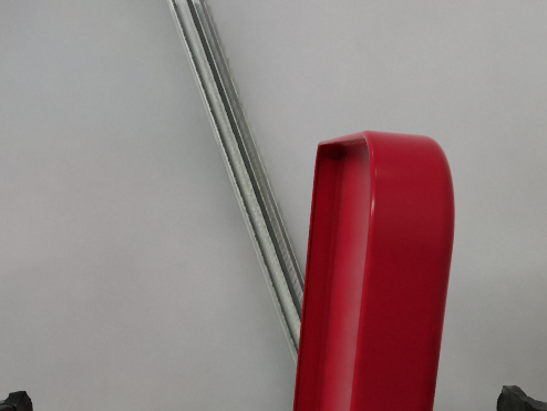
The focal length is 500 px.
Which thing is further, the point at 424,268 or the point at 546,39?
the point at 546,39

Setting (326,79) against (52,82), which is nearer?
(326,79)

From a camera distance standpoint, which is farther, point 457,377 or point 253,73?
point 253,73

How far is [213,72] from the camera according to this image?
0.63 m

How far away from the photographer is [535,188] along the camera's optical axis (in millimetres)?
374

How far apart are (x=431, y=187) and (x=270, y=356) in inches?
22.68

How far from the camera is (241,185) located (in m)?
0.62

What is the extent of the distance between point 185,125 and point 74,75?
5.32 inches

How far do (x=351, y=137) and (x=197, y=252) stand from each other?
0.51 m

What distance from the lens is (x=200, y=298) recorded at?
1.950ft

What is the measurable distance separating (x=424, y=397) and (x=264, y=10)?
0.55 m

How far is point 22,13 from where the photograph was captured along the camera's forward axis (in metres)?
0.56

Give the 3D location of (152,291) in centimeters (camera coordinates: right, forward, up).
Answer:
(-13.4, 56.6, -9.6)

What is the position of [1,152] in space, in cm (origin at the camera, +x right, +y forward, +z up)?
(-27.2, 51.8, 5.3)

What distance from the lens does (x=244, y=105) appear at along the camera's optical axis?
25.66 inches

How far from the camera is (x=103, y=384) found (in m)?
0.52

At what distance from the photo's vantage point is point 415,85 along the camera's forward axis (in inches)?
17.16
